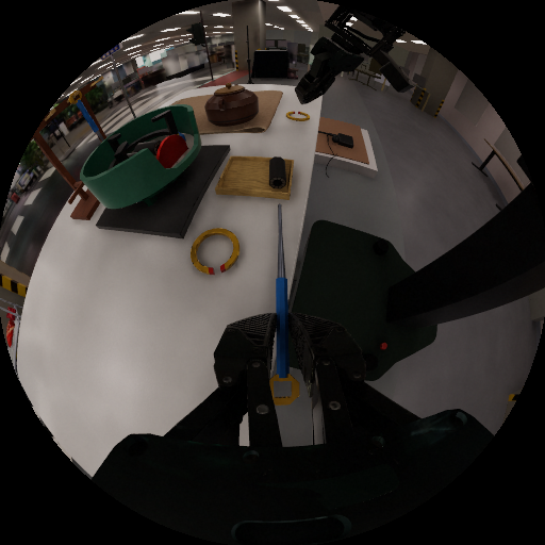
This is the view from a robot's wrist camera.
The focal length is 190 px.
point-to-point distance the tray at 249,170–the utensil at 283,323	8.6 inches
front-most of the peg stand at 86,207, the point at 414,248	The peg stand at 86,207
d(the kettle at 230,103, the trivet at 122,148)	9.4 inches
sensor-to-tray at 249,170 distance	9.8 inches
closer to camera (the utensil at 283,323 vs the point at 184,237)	The utensil at 283,323
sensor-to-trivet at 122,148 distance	5.1 inches
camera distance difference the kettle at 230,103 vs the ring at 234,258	2.3 inches
